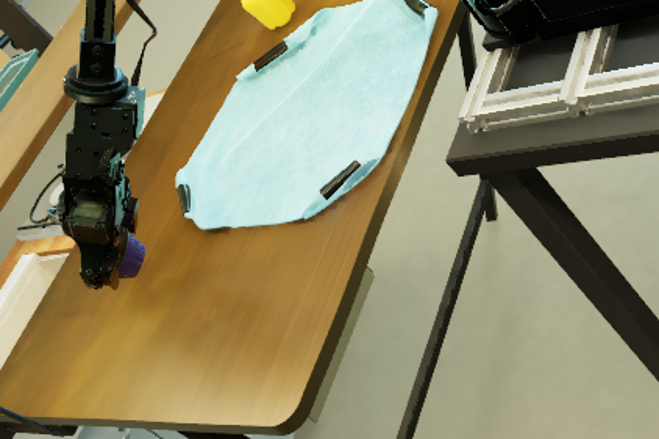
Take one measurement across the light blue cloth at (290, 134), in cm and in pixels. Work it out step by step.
Physical span: about 31.1 cm
Opposite edges: (184, 216), (435, 23)
Apparent span = sqrt((435 - 184)^2 + (216 - 23)^2) = 317 px
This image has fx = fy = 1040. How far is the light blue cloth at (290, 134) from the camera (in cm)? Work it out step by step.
Distance from the camera = focal length * physical span / apparent span = 1040 * 31.1 / 317 = 102.0 cm
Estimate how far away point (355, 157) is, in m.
0.926
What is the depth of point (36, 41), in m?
1.756
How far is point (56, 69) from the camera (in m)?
1.175
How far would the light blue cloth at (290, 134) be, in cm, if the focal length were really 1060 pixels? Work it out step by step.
Distance from the camera = focal length * physical span / apparent span = 1060 * 31.1 / 317 = 104.0 cm
